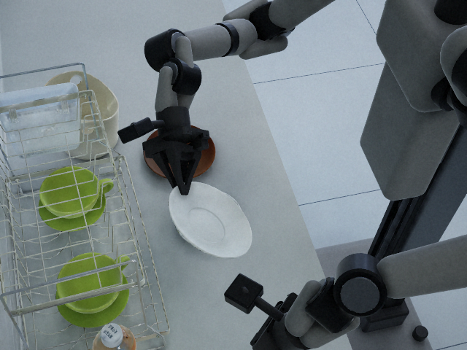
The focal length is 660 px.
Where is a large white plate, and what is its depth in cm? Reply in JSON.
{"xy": [210, 215], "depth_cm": 110.7}
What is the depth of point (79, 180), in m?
1.28
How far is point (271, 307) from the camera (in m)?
0.91
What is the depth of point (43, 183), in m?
1.24
